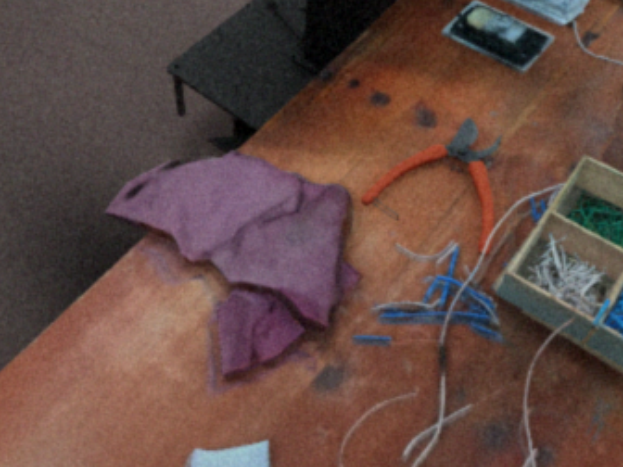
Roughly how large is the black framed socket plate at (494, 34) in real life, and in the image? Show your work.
True span ≈ 12.1 cm
Edges: (457, 14), (539, 55)
Apparent span = √((539 - 457)² + (55 - 14)²) = 92 px
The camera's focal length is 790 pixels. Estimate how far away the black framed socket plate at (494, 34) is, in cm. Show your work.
Distance = focal length · true span / apparent span = 790 · 12.1 / 92 = 103.9 cm
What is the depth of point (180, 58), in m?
1.797
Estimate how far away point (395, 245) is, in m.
0.875
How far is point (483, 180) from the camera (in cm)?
91.0
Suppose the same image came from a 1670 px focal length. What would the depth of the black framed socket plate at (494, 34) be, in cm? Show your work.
Distance = focal length · true span / apparent span = 1670 · 12.1 / 92 = 219.6 cm
